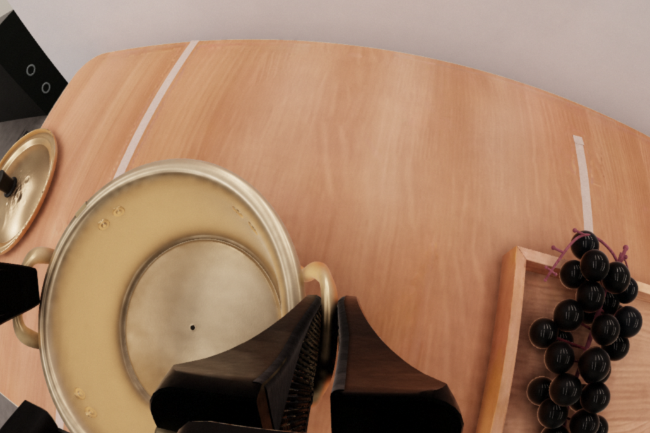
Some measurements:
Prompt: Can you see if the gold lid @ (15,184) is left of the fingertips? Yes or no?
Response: Yes

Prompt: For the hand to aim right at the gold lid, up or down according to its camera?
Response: Needs to go up.

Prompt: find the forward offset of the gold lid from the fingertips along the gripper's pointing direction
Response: Around 6.0 inches to go.

